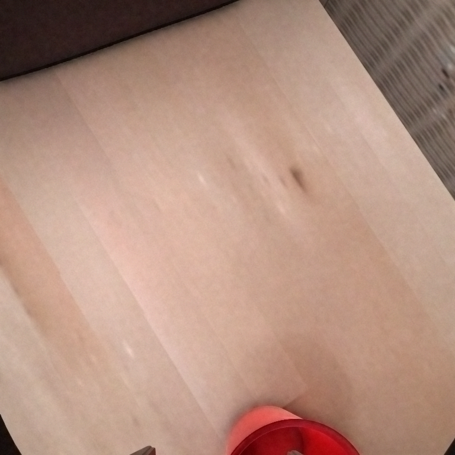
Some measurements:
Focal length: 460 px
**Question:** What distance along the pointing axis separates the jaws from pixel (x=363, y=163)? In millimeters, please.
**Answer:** 217 mm

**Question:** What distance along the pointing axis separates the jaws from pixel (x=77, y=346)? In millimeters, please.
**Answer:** 134 mm

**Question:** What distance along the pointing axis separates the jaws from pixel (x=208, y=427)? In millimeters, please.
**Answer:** 115 mm

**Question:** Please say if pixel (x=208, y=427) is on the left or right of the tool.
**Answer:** left

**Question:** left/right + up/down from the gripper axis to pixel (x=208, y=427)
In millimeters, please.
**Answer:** 11 mm left / 111 mm down

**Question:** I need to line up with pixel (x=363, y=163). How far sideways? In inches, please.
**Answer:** 3.8 in right

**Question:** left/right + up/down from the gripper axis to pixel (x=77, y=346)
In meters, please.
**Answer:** 0.096 m left / 0.063 m down

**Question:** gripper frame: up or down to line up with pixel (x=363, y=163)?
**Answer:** up

